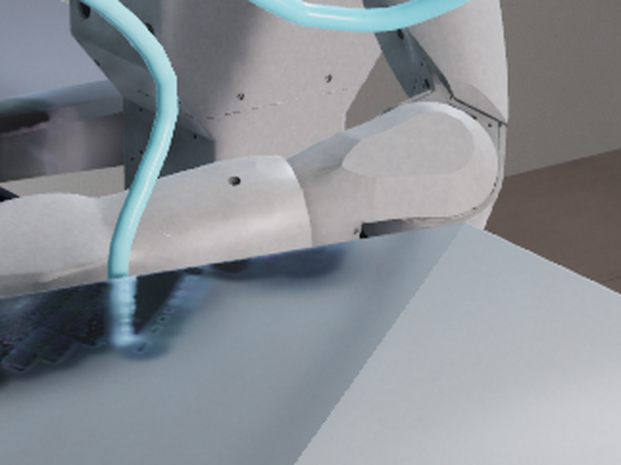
Prompt: Would you say the light blue hose @ x=168, y=83 is behind the light grey slab @ x=329, y=433, depth-wise, from the camera's view? Answer yes or no.
Response: yes

Prompt: point x=479, y=458 further than 3 meters from cam
Answer yes or no.
Response: no

Prompt: Please determine how far apart point x=99, y=20 and the light blue hose @ x=168, y=83 are. Answer in a sentence.
Response: The vector from point x=99, y=20 to the light blue hose @ x=168, y=83 has a length of 0.89 meters.

Prompt: Looking at this photo, is point x=164, y=367 farther from the camera than point x=99, y=20? Answer yes or no.
Response: no

Prompt: Depth comparison between point x=606, y=431 and point x=366, y=133: which is farther? Answer in a sentence.
Response: In terms of distance to the camera, between point x=606, y=431 and point x=366, y=133 the larger belongs to point x=366, y=133.

